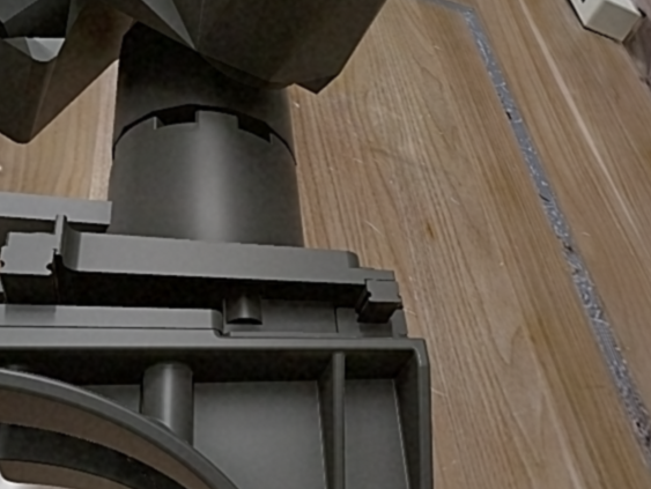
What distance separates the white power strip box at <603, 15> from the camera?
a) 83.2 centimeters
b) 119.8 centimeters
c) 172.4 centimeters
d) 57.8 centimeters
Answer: a) 83.2 centimeters
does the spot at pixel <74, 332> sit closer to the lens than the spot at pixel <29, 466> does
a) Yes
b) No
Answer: a) Yes
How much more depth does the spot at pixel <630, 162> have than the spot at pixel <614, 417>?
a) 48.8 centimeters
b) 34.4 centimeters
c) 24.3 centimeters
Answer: c) 24.3 centimeters
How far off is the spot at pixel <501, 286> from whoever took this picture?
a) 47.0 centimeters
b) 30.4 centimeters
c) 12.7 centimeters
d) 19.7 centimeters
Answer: a) 47.0 centimeters
